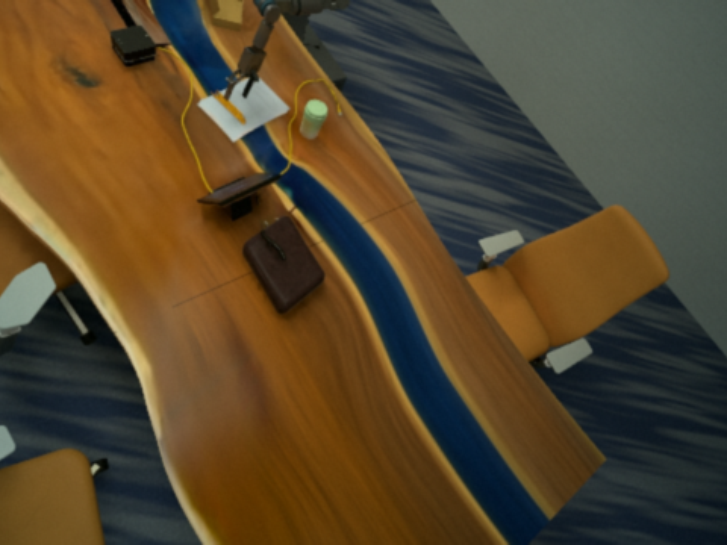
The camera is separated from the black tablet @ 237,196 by 1.49 m.
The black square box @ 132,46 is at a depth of 1.74 m.
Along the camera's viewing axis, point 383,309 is 1.71 m out.
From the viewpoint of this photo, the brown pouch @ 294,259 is 1.59 m away.
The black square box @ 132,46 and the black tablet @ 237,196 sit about 0.80 m from each other.
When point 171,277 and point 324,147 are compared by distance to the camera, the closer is point 171,277.
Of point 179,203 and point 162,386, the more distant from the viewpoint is point 179,203.
